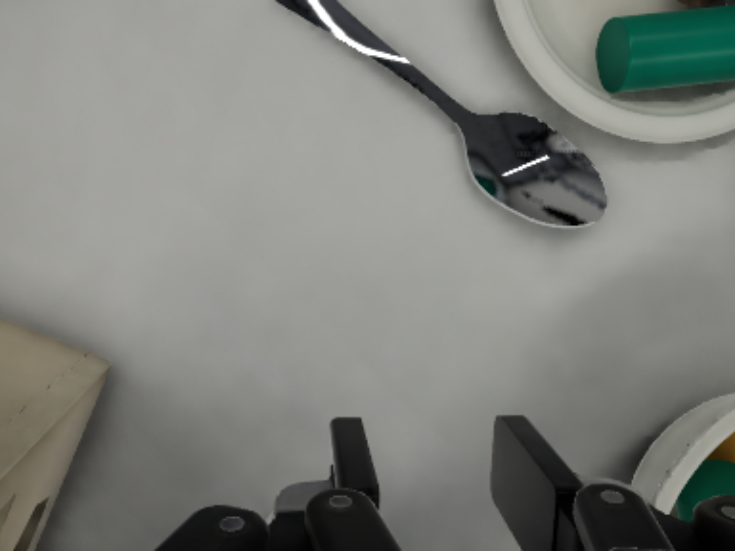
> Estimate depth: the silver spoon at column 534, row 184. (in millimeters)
I'd say 296 millimetres.
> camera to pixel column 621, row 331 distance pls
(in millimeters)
The depth is 316 millimetres.
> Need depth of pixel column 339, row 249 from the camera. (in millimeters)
The depth is 296 millimetres.
